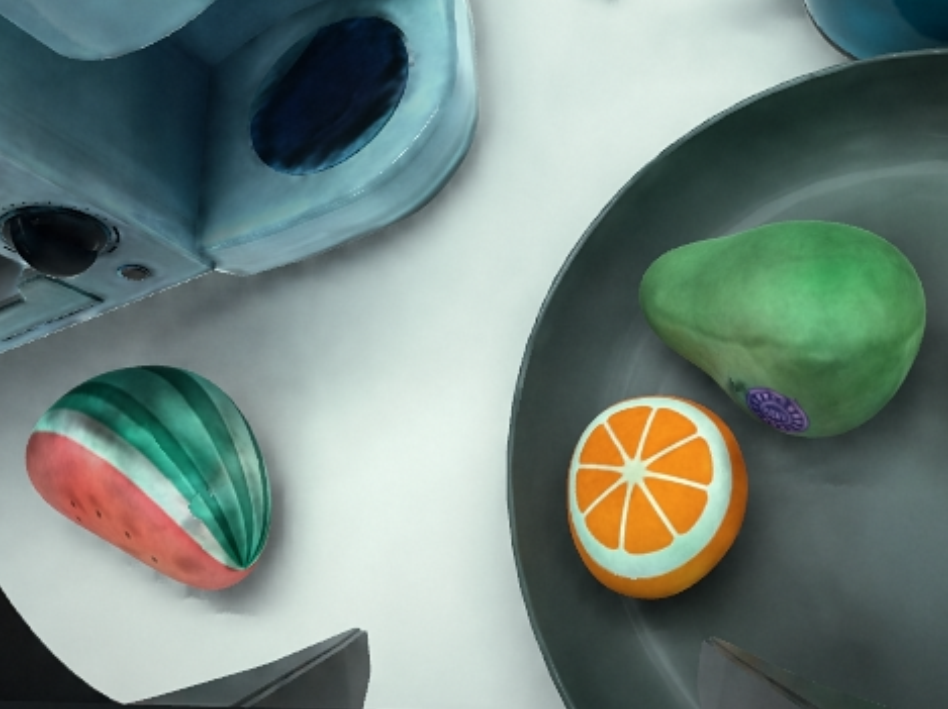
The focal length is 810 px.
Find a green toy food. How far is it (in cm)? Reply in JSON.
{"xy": [775, 316], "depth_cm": 21.8}
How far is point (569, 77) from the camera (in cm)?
36.5
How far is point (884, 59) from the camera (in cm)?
26.5
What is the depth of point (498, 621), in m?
0.276
